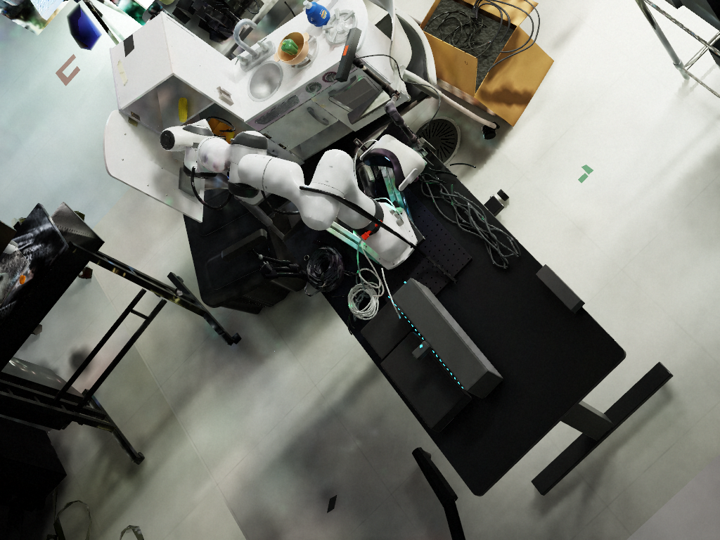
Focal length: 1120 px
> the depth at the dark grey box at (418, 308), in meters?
Approx. 3.43m
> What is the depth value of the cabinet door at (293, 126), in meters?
Approx. 4.18m
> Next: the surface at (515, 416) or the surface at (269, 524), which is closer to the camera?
The surface at (515, 416)
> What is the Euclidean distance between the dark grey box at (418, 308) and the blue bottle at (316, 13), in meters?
Approx. 1.20m
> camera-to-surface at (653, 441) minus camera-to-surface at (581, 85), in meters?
Approx. -0.64m
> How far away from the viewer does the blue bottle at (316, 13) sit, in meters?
Approx. 3.95m
